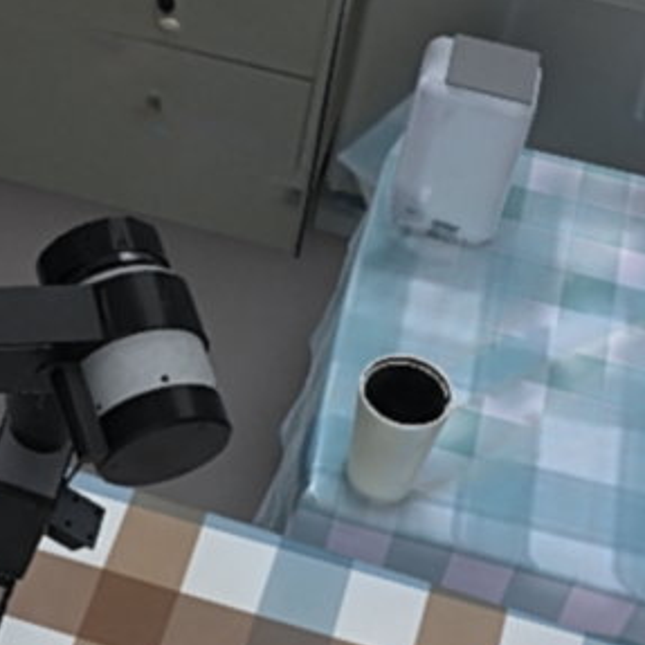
the depth at the beige tumbler at (403, 387)? Use m.
1.33
the depth at the white rounded box at (437, 189)? Use m.
1.54
the depth at the spot at pixel (55, 441)? Use m.
0.74
the depth at the spot at pixel (19, 349)? Use m.
0.58
the depth at the spot at pixel (268, 396)? Use m.
1.88
